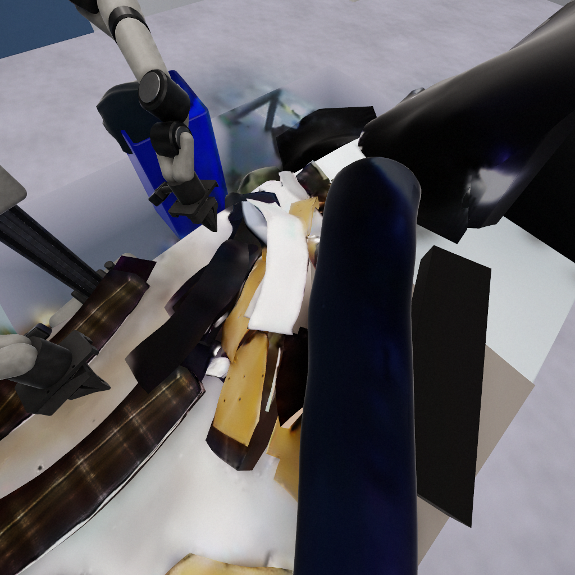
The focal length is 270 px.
The range from the camera to the large dark fabric roll @ (343, 521) is 12.0 inches.
The depth of the long white strip @ (282, 305) is 20.7 inches.
In camera coordinates, the spot at pixel (383, 418) has a depth of 13.5 inches.
